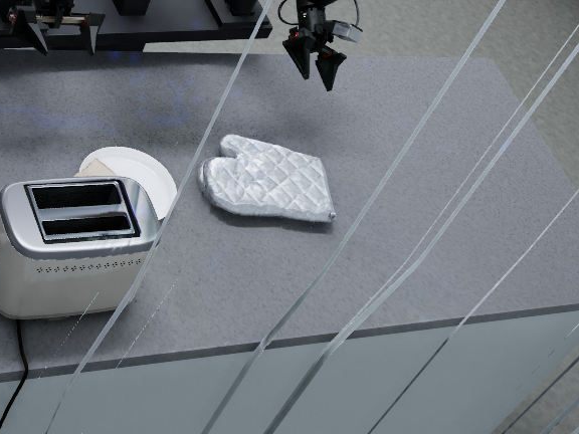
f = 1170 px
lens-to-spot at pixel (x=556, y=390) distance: 3.42 m
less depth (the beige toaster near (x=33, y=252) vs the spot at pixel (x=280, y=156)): The beige toaster near (x=33, y=252)
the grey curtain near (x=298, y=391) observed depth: 2.24 m
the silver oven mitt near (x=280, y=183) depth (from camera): 2.29 m
